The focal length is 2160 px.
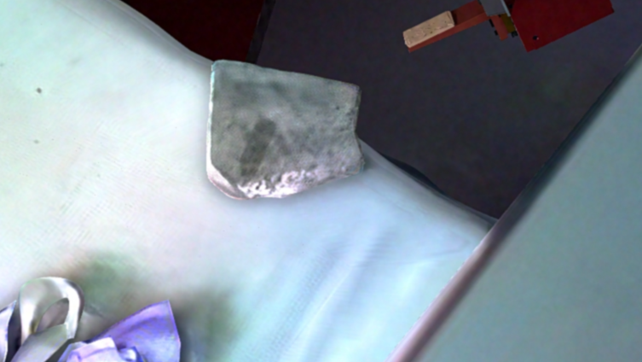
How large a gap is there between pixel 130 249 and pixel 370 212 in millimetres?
190

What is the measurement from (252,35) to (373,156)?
694mm

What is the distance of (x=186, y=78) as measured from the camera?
5.724 feet

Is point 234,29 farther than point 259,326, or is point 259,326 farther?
point 234,29

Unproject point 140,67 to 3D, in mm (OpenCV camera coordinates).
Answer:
(-147, -92, 1749)

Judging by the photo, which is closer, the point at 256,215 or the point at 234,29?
the point at 256,215

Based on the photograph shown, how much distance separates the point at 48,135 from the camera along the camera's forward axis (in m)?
1.719

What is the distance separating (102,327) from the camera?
1643 millimetres

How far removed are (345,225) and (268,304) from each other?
0.090m

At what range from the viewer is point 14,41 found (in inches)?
69.21

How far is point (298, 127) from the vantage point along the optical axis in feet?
5.565

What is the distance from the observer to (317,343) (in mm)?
1640

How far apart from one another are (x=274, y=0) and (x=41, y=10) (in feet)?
2.452

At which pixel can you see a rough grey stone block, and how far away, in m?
(297, 131), 1.695 m

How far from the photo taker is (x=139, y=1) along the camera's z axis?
2.407 metres

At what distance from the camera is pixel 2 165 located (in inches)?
67.15

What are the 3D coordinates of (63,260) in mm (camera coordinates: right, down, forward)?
(-199, 62, 1668)
